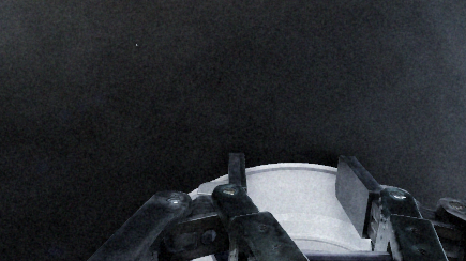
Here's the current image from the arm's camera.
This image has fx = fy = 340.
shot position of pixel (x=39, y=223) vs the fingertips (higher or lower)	Lower.
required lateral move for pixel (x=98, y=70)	Left.
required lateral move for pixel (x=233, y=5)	Left.
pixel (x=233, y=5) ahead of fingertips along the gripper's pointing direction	2.7 centimetres.
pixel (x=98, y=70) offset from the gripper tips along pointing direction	1.7 centimetres.
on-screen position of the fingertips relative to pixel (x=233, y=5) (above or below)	Below.
